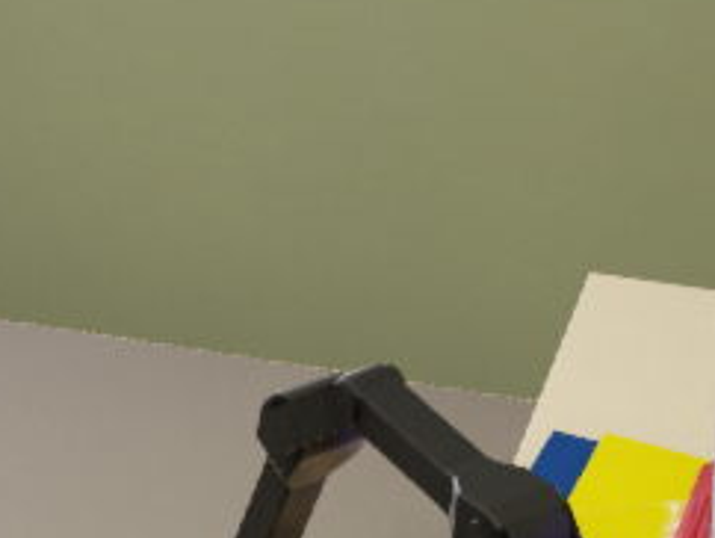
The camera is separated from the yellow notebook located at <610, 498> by 2.79 m.
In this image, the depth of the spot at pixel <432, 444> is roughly 2.18 m.
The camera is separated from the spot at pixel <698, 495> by 2.78 m.
